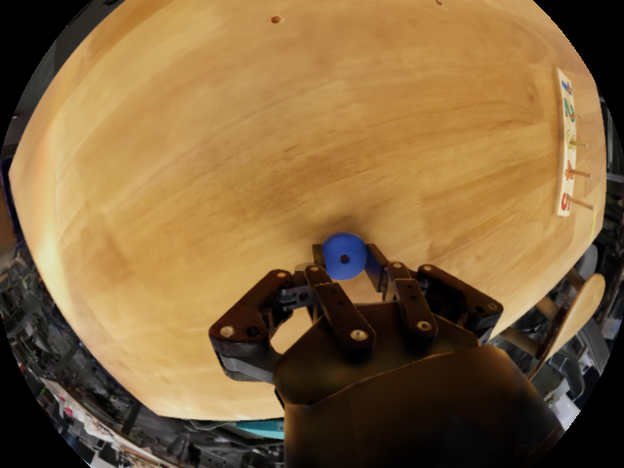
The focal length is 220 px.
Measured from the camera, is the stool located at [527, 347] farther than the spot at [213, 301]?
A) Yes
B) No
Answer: A
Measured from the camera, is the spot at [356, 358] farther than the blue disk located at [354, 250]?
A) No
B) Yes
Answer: A
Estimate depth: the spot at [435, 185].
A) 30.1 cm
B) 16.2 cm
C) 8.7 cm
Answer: B
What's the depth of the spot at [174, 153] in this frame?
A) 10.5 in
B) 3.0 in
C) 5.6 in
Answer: C
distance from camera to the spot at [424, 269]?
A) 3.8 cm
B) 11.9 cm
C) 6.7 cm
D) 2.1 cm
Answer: B
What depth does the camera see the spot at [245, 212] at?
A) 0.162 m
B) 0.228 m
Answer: A
